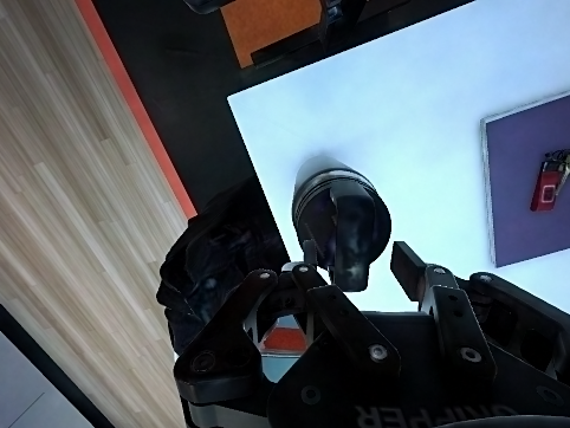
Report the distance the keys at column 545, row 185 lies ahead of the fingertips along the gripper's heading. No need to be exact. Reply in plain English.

10 inches.

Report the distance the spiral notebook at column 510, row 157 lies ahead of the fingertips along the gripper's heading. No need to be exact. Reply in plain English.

10 inches.

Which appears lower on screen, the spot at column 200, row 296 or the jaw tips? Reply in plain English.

The spot at column 200, row 296 is lower in the picture.

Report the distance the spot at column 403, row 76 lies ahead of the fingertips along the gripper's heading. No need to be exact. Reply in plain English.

10 inches.

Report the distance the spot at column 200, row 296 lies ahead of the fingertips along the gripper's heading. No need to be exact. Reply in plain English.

7 inches.

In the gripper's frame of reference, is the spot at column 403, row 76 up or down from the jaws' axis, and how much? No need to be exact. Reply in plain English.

For the arm to point straight at the spot at column 403, row 76, its up/down shift in the end effector's frame is 6 inches up.

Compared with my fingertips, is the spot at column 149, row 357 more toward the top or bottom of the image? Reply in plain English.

The spot at column 149, row 357 is nearer the bottom of the image than the fingertips.

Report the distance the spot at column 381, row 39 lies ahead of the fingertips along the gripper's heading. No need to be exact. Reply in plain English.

10 inches.

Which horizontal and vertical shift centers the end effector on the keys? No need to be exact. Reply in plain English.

14 inches right and 0 inches up to line up with the keys.

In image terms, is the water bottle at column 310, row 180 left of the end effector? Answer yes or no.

Yes

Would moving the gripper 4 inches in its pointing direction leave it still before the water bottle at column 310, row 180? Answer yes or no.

No

